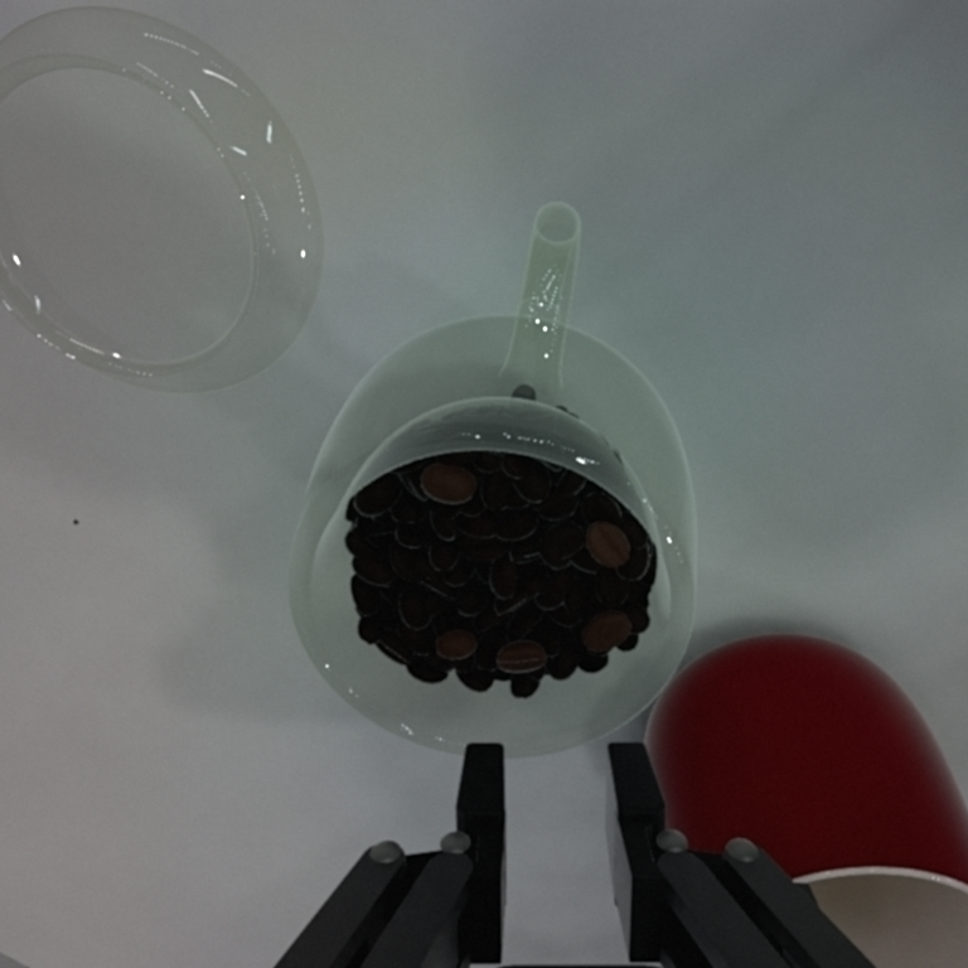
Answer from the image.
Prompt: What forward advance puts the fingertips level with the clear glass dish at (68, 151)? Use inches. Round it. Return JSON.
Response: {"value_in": 3}

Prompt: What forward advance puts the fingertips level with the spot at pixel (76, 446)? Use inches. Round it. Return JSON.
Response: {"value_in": 4}

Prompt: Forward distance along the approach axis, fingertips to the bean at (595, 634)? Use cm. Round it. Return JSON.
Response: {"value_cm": 3}

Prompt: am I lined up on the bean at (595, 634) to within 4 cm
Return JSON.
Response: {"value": true}

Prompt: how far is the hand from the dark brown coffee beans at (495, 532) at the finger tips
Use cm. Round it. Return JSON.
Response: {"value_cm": 5}

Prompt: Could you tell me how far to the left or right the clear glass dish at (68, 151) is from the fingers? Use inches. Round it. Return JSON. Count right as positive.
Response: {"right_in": -5}

